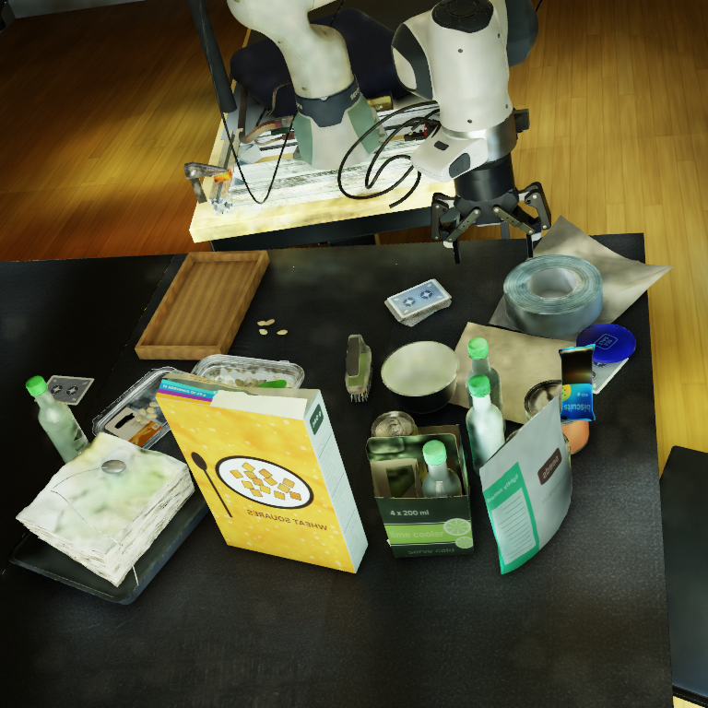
[INFO] estimated depth of the box seen at column 225, row 434: 1029 millimetres
[INFO] straight-line distance the blue-grey tape roll seen at column 540, row 272 to the box seen at column 225, row 434: 648 millimetres
[INFO] sensor-to-blue-grey tape roll seen at column 540, row 272 distance: 1441 millimetres
